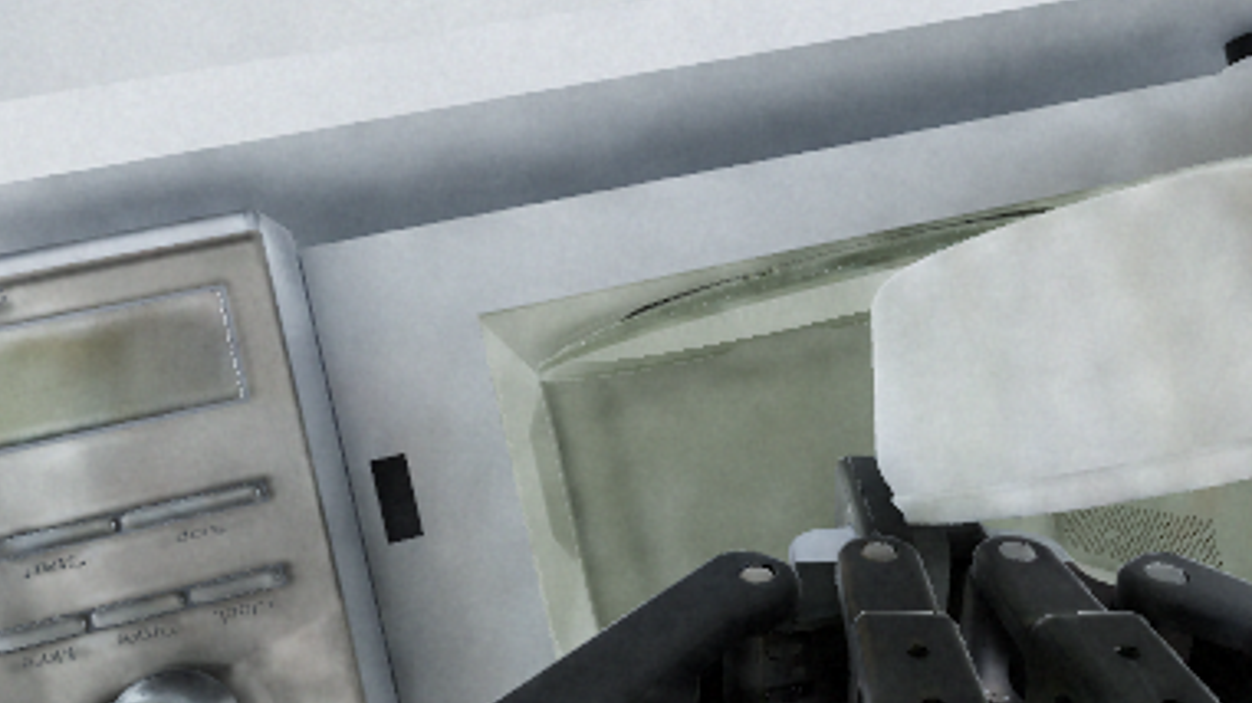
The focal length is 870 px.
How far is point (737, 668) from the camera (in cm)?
11.9
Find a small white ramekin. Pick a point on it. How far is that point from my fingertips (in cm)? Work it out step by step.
Where the fingertips would meet: at (882, 502), depth ≈ 17.1 cm
Small white ramekin: at (1112, 317), depth ≈ 12.1 cm
Forward = object depth - fingertip depth = 12.1 - 17.1 = -5.0 cm
Right of the fingertips ≈ 2.2 cm
Down from the fingertips ≈ -3.3 cm
Straight-line distance = √(forward² + right² + down²) = √((-5.0)² + 2.2² + (-3.3)²) = 6.4 cm
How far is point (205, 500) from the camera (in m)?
0.209
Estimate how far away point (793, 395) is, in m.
0.579
